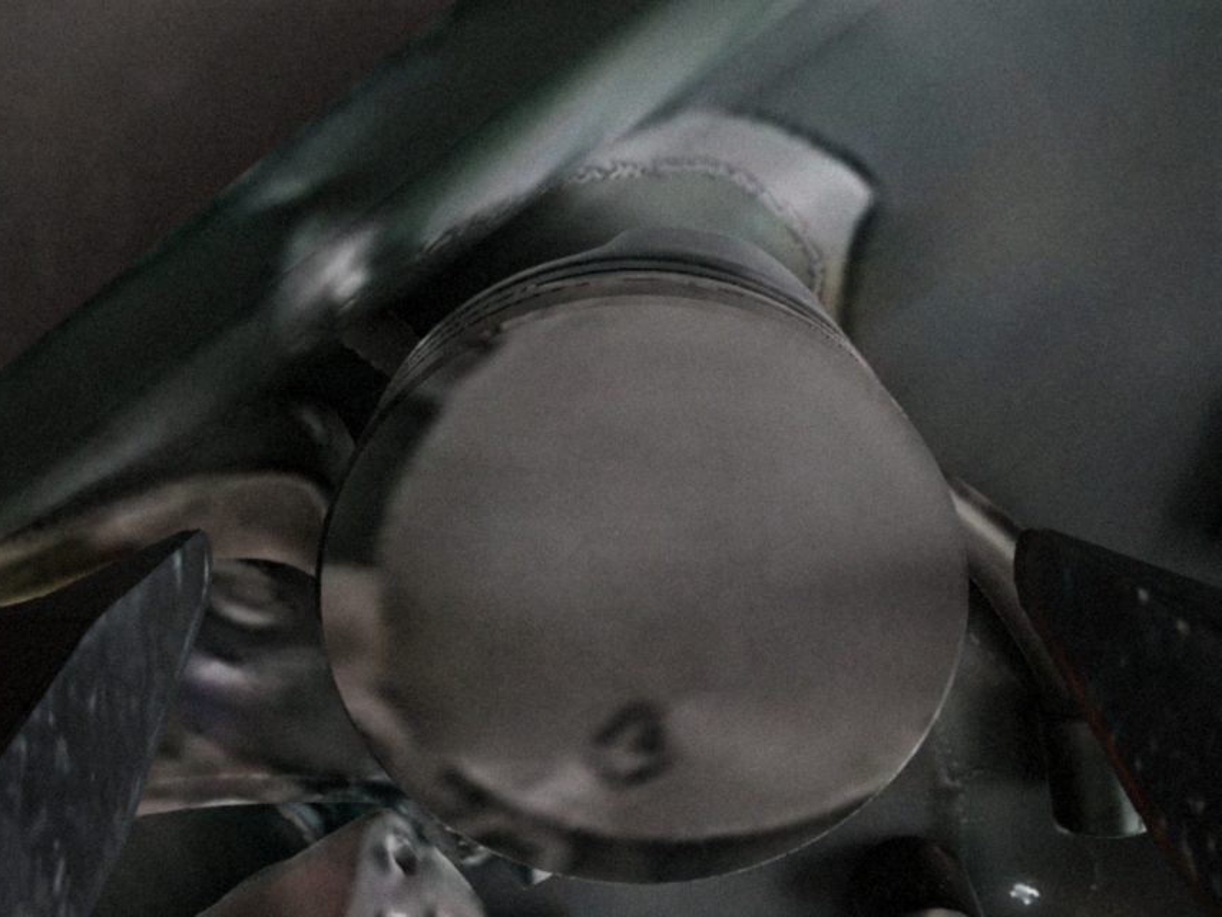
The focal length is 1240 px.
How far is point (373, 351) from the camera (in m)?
0.177
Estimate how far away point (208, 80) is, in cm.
18.1
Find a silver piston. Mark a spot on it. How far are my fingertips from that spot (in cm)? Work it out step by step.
Where the fingertips would meet: pixel (604, 530), depth ≈ 13.5 cm
Silver piston: pixel (669, 553), depth ≈ 11.7 cm
Ahead = object depth - fingertip depth = 11.7 - 13.5 = -1.8 cm
Right of the fingertips ≈ 0.4 cm
Down from the fingertips ≈ 0.1 cm
Straight-line distance = sqrt(ahead^2 + right^2 + down^2) = sqrt((-1.8)^2 + 0.4^2 + 0.1^2) = 1.8 cm
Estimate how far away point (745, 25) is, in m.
0.151
